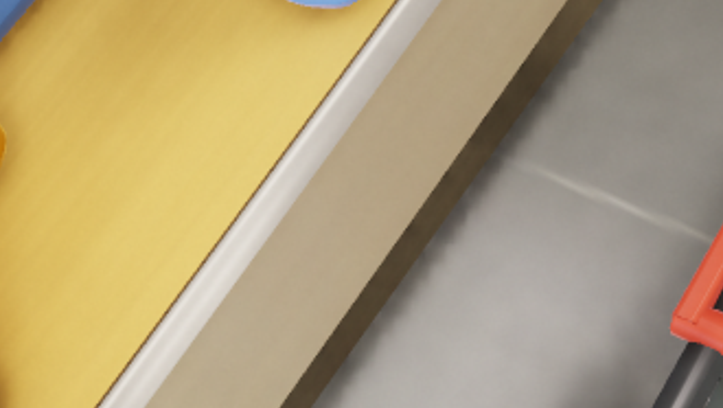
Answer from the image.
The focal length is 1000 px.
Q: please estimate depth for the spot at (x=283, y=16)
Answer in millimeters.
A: 404mm.
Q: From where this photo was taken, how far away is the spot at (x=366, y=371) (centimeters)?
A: 49.5cm.
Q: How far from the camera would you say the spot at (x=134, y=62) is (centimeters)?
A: 42.3cm.
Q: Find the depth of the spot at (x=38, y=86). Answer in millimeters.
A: 439mm.
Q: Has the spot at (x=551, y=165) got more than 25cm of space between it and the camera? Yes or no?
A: Yes.
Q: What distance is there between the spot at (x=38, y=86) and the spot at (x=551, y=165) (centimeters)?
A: 25.2cm.
